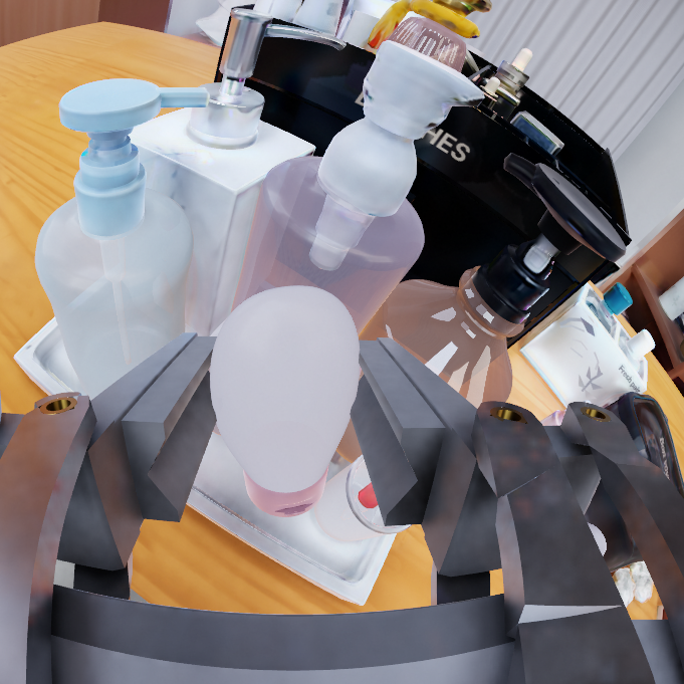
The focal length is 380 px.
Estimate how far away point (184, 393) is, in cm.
7.0
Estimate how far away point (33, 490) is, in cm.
3.0
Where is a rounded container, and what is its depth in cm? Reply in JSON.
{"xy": [308, 350], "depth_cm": 8.7}
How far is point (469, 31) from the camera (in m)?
0.14
